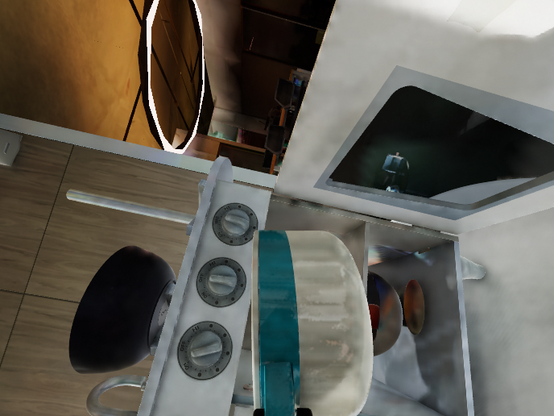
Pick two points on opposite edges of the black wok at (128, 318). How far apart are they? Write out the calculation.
Actual size ≈ 10.7 cm
Edge pixels: (82, 297), (158, 332)
Apparent size = √((158 − 82)² + (332 − 297)²) = 84 px
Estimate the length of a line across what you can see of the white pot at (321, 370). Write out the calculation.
Actual size ≈ 5.7 cm
Edge pixels: (252, 347), (372, 347)
Apparent size = 372 − 252 = 120 px
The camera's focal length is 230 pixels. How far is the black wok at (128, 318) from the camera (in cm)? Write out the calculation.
Depth = focal length × actual size / apparent size = 230 × 10.7 / 84 = 29.3 cm
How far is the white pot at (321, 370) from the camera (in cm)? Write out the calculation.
Depth = focal length × actual size / apparent size = 230 × 5.7 / 120 = 10.9 cm
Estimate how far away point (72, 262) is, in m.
1.515
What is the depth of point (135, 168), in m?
1.633
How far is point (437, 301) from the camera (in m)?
0.362
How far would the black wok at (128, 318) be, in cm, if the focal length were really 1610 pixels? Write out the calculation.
Depth = focal length × actual size / apparent size = 1610 × 10.7 / 84 = 205.1 cm
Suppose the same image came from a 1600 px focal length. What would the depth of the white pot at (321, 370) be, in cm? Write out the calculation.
Depth = focal length × actual size / apparent size = 1600 × 5.7 / 120 = 76.0 cm
